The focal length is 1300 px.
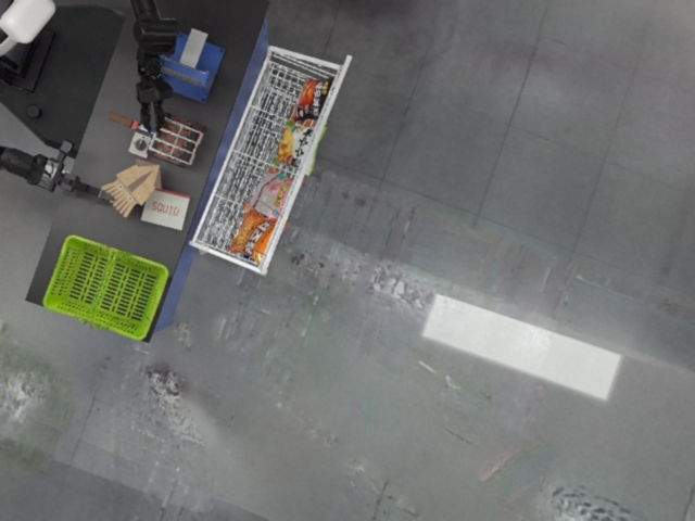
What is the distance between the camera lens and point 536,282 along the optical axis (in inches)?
209.50

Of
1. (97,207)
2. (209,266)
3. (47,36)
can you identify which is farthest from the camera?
(209,266)

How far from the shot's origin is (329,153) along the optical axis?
5285 mm

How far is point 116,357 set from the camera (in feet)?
17.188

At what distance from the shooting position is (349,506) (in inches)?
207.80

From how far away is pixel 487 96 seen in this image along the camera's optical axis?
5.318 m

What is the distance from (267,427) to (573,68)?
192.6 centimetres

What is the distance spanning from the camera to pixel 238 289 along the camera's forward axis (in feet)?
17.270

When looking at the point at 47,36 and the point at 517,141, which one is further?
the point at 517,141

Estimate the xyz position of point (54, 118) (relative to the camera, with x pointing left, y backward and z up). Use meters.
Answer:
(1.113, -4.947, 0.539)

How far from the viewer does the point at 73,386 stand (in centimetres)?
523.0

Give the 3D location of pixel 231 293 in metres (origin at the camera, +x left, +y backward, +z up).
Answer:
(0.468, -5.262, -0.134)

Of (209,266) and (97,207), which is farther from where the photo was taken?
(209,266)

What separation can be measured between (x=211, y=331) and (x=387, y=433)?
826 mm

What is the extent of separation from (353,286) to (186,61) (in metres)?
1.422

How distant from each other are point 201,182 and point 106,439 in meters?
1.396

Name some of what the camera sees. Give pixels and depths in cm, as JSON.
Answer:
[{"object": "stove", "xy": [138, 147], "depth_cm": 429.5}, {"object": "snack rack", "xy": [289, 201], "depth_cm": 384.5}, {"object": "squid", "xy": [133, 180], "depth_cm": 420.6}, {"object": "white box", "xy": [160, 202], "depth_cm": 434.4}, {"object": "green shopping basket", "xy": [78, 244], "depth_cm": 426.3}]

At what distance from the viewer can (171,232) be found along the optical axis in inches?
171.53
